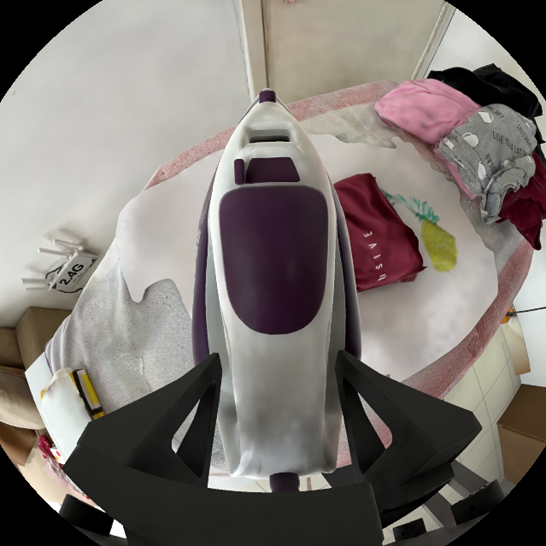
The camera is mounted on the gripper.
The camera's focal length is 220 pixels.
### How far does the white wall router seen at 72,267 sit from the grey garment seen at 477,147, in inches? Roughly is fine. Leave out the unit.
43

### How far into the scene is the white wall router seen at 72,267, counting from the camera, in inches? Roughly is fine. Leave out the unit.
22

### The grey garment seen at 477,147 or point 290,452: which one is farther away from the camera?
grey garment seen at 477,147

